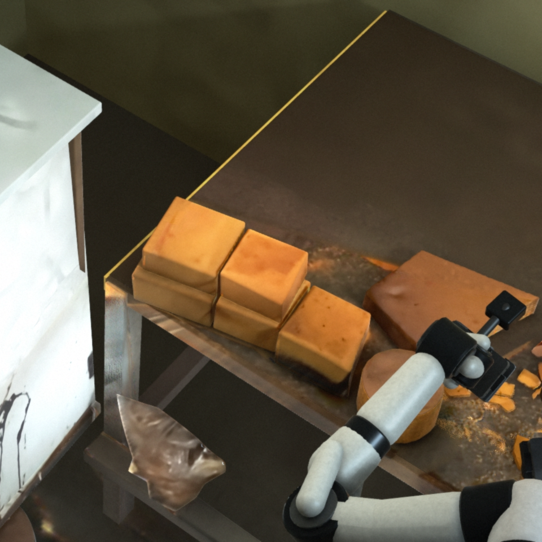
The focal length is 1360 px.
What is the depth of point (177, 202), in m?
2.31
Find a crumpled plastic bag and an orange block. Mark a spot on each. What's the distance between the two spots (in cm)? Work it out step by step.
Crumpled plastic bag: at (160, 449), depth ≈ 251.1 cm
Orange block: at (247, 275), depth ≈ 221.3 cm
Gap across the image ≈ 35.3 cm
Depth gap = 251.1 − 221.3 = 29.8 cm
Distance = √(gap across the image² + depth gap²) = √(35.3² + 29.8²) = 46.2 cm
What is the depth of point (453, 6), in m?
2.82
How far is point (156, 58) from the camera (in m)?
3.55
